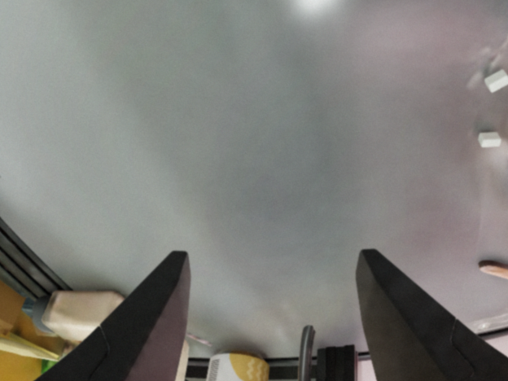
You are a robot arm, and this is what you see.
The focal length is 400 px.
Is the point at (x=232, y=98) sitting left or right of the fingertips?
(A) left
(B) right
(A)

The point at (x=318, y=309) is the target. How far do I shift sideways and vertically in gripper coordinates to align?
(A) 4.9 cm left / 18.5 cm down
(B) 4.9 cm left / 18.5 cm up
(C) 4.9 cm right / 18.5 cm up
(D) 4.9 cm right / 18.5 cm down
(D)

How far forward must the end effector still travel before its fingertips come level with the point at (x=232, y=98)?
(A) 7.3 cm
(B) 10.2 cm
(B)

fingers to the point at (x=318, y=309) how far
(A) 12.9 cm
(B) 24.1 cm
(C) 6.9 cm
(B)

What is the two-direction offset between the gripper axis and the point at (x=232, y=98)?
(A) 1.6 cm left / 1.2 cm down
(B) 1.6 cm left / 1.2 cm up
(B)

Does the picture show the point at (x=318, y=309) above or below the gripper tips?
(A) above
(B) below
(B)

